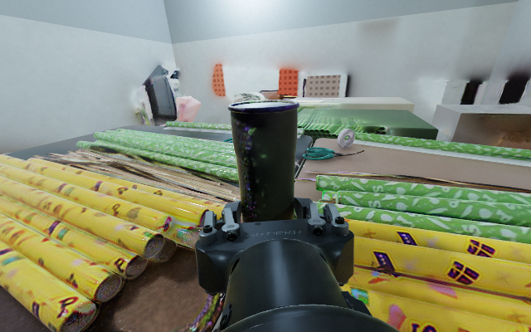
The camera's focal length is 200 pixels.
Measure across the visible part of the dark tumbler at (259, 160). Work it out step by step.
Actual size ≈ 5.3 cm
Edge pixels: (236, 162), (295, 158)
Size in pixels = √((295 - 236)² + (162 - 158)²) = 59 px
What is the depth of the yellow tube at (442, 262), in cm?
18.8
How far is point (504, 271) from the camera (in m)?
0.179
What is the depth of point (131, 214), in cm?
28.0
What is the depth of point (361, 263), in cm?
20.9
